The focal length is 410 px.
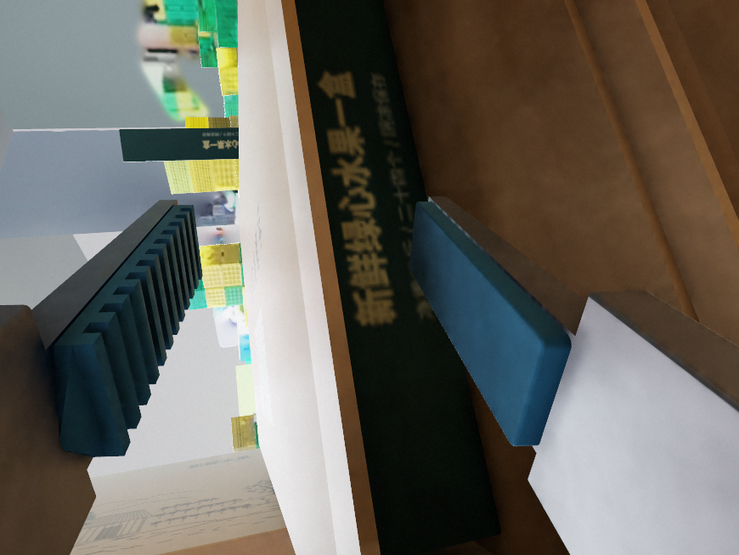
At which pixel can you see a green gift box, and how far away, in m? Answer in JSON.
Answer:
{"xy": [195, 149], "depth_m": 0.823}

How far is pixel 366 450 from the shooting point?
0.154 meters

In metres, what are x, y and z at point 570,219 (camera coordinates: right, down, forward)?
(0.052, -0.016, 0.118)

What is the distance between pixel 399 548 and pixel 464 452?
41 mm

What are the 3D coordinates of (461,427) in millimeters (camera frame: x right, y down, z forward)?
(33, 58, 168)

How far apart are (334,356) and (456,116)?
4.92 inches

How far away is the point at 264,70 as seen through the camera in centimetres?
14.3

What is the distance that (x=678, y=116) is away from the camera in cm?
9.3

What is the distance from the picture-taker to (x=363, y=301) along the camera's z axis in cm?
16.8

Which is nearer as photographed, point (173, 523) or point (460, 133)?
point (460, 133)

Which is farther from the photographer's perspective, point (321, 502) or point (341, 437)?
point (321, 502)

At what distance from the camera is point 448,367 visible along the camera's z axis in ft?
0.566

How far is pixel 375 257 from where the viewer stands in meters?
0.175

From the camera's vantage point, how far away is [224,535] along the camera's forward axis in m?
0.336

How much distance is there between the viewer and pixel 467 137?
0.157 meters

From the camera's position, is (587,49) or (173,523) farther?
(173,523)

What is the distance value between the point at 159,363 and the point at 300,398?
0.074 m

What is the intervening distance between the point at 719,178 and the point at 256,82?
16.1 centimetres
